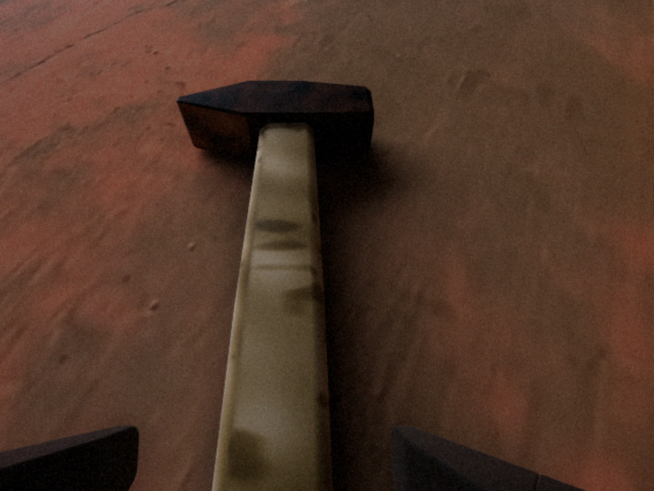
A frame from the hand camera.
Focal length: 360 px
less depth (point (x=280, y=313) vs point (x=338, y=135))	point (x=280, y=313)
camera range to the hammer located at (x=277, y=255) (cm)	9.7
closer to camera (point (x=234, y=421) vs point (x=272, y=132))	point (x=234, y=421)
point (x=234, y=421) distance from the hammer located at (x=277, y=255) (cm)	4.1
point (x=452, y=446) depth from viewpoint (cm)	5.8
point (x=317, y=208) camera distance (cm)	11.0
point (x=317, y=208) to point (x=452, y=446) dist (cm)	7.2
